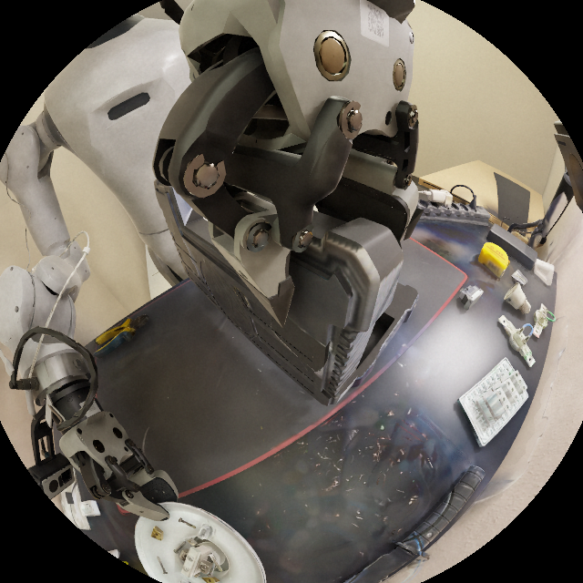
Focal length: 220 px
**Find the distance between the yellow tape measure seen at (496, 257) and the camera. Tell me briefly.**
About 29.9 cm.

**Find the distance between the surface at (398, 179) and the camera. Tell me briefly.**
About 7.8 cm.

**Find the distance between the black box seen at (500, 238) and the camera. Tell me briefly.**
About 34.6 cm.

